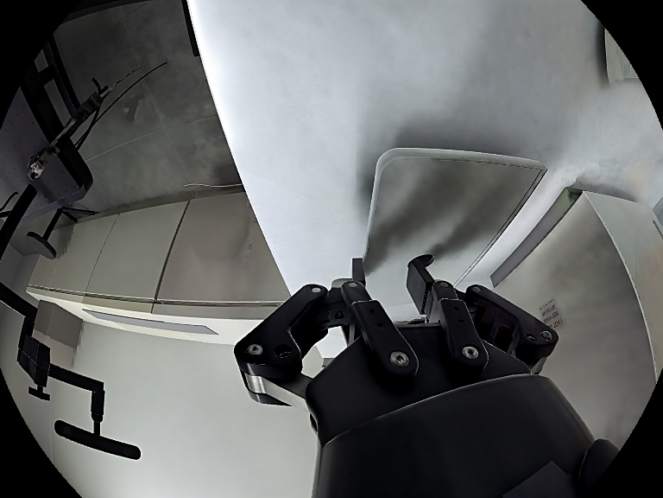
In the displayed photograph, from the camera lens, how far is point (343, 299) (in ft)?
0.38

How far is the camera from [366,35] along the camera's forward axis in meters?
0.07

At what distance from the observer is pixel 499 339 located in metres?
0.10

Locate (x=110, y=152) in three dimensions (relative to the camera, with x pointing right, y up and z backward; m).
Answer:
(-1.209, 0.528, -0.862)

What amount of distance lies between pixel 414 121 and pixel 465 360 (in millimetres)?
106

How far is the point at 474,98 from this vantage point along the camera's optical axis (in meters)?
0.09

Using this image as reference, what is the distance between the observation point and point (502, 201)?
10.9 centimetres

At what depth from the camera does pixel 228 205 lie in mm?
1062

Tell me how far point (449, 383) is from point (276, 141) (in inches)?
4.96

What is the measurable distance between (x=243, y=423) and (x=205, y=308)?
639 millimetres

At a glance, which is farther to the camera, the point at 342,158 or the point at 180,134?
the point at 180,134

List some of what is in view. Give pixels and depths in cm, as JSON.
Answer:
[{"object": "shallow rectangular tray", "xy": [490, 157], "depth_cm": 8.8}]

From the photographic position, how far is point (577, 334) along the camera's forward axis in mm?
112

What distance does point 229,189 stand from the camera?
1.17 m

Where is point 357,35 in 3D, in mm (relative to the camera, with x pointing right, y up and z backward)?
(10, 84, -69)

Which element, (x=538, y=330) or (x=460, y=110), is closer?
(x=538, y=330)

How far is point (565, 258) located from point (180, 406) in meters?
1.52

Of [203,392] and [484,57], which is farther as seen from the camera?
[203,392]
